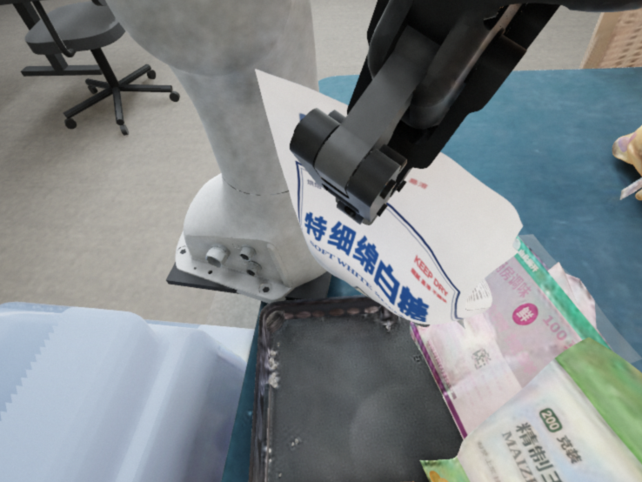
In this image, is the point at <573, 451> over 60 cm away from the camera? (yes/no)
no
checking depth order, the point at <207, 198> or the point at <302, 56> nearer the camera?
the point at <302, 56>
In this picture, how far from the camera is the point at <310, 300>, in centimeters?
about 42 cm
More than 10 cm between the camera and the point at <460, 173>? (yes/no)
yes
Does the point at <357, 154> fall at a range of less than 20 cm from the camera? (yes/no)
yes
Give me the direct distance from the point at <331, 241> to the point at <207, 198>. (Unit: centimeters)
about 25 cm
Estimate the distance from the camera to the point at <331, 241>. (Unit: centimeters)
about 24 cm
